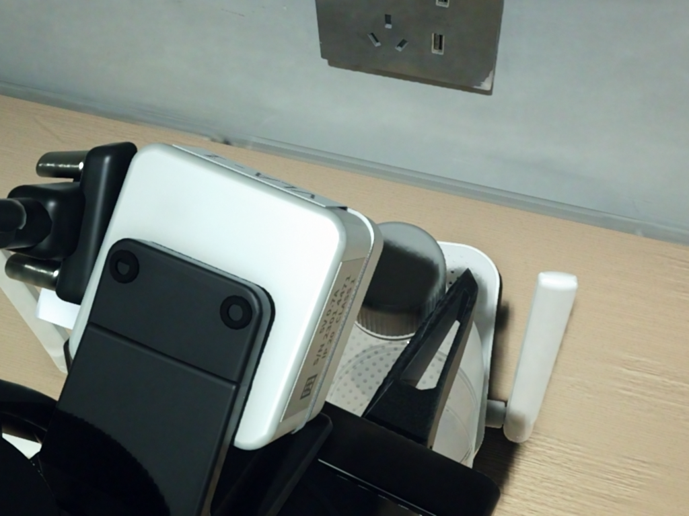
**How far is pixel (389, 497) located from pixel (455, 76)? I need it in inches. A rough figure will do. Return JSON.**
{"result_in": 12}

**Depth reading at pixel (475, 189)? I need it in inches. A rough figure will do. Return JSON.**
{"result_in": 23}

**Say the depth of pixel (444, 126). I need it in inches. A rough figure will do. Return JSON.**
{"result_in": 21}

